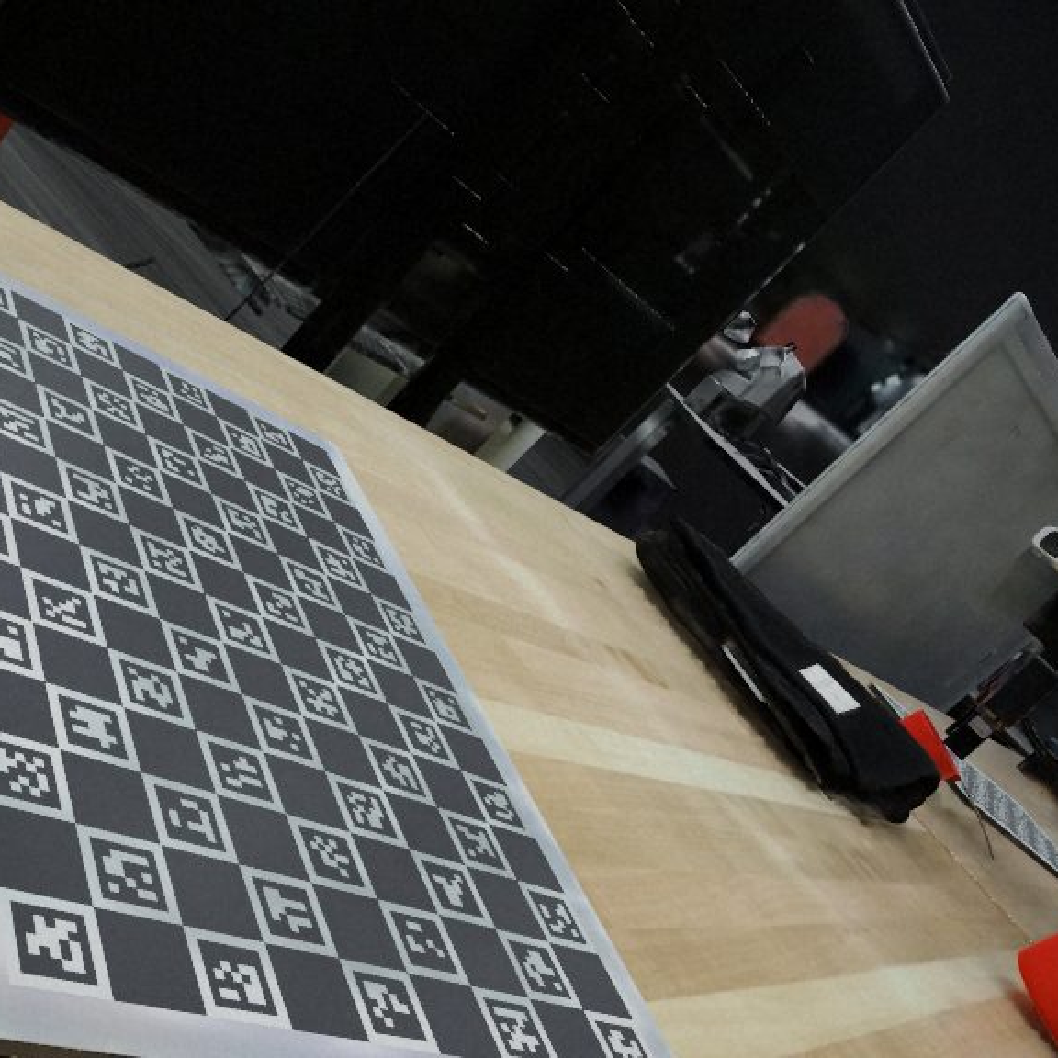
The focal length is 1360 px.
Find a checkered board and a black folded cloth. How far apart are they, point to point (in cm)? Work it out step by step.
Checkered board: pixel (168, 568), depth ≈ 36.7 cm
Black folded cloth: pixel (818, 713), depth ≈ 89.1 cm
Difference across the image ≈ 36.3 cm
Depth difference = 89.1 - 36.7 = 52.4 cm
Total distance = √(difference across the image² + depth difference²) = √(36.3² + 52.4²) = 63.7 cm
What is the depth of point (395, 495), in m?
0.667
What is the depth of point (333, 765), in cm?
34.3
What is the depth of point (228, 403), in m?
0.502
